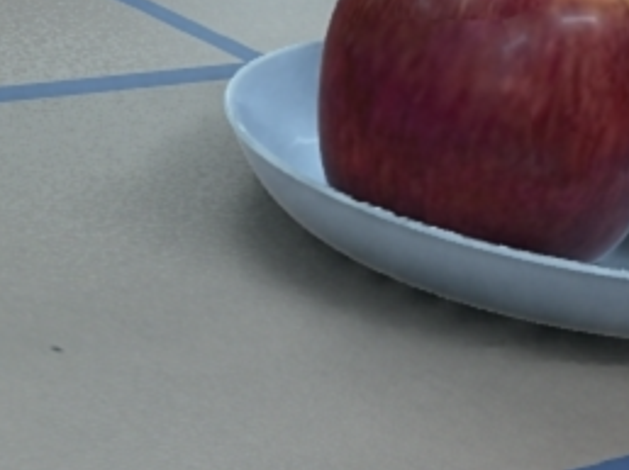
Which object, pixel column 618, row 376 or pixel column 35, row 32, has more distance to the camera? Answer: pixel column 35, row 32
Give me the range from the camera to pixel column 625, row 332. I need it in mm. Leave out the unit. Answer: 665
What's the as-the-crow-flies distance from pixel column 625, row 332 to pixel column 591, row 86 (mm)? Leave out the unit. Answer: 55
Estimate the camera's range to pixel column 588, row 300. I need it in mm. Leave out the unit. Answer: 656
Pixel column 591, row 86 is how far from the camera (mm)? Leave out the unit. Answer: 652
Camera-to-pixel column 1, row 320 range (mm)? Leave out the unit. Answer: 638
I want to know how far pixel column 618, row 376 is from pixel column 1, row 351. I need it in mm. Leave out the unit. Answer: 133
Calculate the distance from pixel column 588, row 300 to pixel column 1, row 320. I need it in mm. Leave out the unit. Answer: 125
